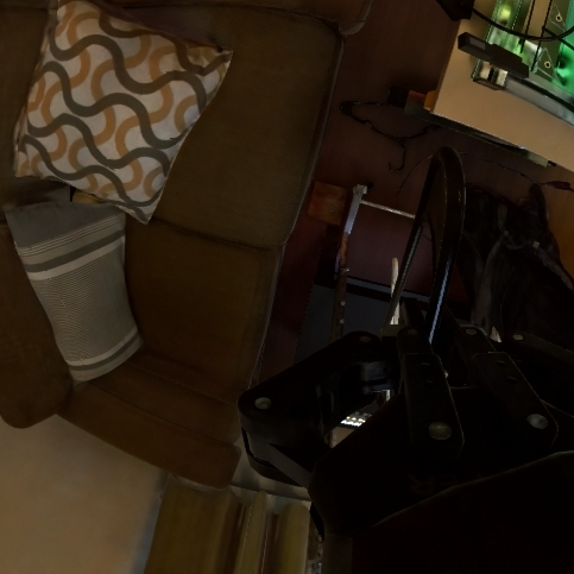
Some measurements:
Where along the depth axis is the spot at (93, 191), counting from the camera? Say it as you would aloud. six hundred eighty-four millimetres
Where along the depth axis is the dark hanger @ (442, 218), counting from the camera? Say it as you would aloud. one hundred sixteen millimetres
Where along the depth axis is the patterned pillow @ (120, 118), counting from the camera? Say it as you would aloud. five hundred fifty-one millimetres
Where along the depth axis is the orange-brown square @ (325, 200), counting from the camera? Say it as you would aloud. one thousand one hundred fifty-five millimetres
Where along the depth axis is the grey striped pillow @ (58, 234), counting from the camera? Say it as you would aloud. six hundred eighty-nine millimetres
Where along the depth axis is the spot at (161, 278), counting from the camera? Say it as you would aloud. nine hundred fifty-four millimetres
